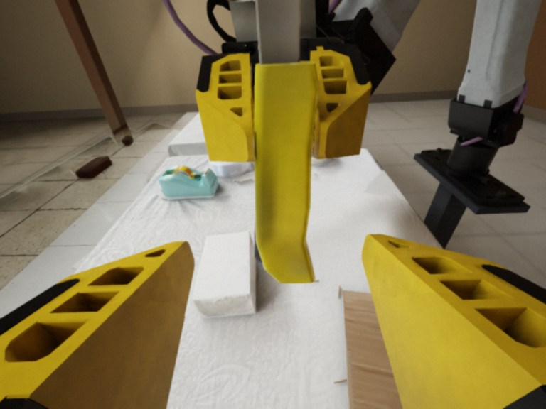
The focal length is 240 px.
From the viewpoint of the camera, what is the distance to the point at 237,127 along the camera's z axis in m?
0.097

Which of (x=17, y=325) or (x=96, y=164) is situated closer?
(x=17, y=325)

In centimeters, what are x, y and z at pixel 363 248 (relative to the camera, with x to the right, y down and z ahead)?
(3.7, 1.8, 9.8)

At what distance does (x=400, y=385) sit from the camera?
0.248 ft

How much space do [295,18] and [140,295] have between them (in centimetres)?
9.6

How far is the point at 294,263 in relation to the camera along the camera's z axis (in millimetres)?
141

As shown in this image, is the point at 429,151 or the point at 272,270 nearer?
the point at 272,270

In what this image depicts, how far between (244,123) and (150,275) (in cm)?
6.4

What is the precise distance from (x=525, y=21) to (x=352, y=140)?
369mm

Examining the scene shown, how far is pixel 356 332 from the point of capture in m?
0.236

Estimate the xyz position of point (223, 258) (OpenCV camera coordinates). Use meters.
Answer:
(-0.060, 0.065, 0.293)

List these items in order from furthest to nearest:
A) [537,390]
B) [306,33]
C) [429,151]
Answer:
[429,151], [306,33], [537,390]

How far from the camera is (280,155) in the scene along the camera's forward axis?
100mm

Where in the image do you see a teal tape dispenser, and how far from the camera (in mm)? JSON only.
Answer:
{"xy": [176, 184], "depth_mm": 460}

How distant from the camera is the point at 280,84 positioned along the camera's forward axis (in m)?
0.084

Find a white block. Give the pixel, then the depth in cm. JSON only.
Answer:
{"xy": [212, 296], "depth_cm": 25.1}

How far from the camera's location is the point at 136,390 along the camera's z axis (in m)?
0.062

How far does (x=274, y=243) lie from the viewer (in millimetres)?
131

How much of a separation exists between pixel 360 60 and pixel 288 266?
0.116 meters

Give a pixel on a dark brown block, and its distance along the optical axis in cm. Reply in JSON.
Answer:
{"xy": [98, 162], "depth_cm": 150.1}
